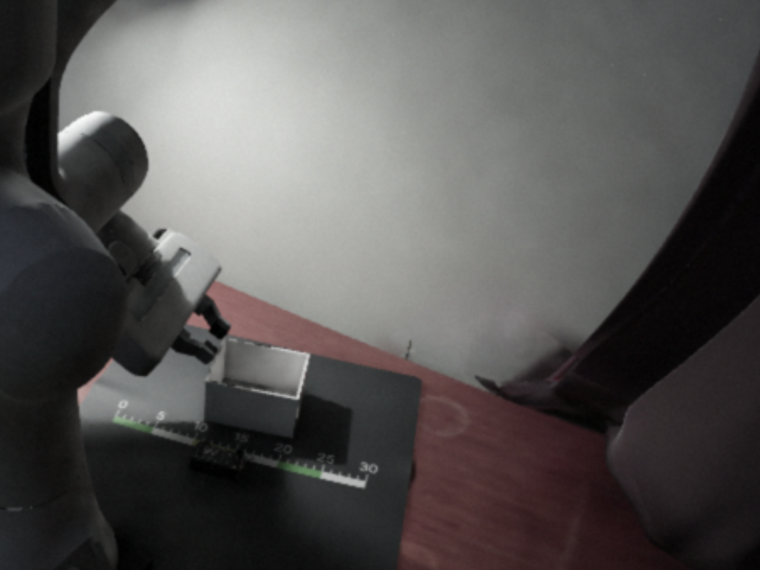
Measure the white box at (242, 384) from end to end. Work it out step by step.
True size ≈ 11.4 cm
Endpoints: (207, 377), (302, 396)
Size in pixels = √((302 - 207)² + (396 - 377)²) = 97 px
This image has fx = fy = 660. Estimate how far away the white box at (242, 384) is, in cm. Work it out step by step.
Distance = focal length × true size / size in pixels = 660 × 11.4 / 97 = 77.6 cm
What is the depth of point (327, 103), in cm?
84.7
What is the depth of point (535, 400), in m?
0.866
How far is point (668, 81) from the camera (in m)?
0.638
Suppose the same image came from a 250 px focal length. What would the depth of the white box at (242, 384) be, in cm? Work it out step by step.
Distance = focal length × true size / size in pixels = 250 × 11.4 / 97 = 29.4 cm
